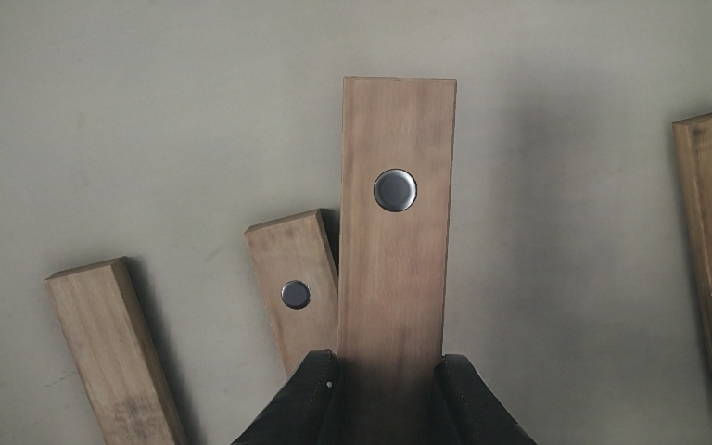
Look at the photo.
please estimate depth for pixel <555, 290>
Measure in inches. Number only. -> 6.1
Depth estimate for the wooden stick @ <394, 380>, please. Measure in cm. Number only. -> 11.1
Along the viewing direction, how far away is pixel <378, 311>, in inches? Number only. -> 4.3
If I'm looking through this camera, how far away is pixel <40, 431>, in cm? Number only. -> 17.1
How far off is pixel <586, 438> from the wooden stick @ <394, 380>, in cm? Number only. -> 7.9
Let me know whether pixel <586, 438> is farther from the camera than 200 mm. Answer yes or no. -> No
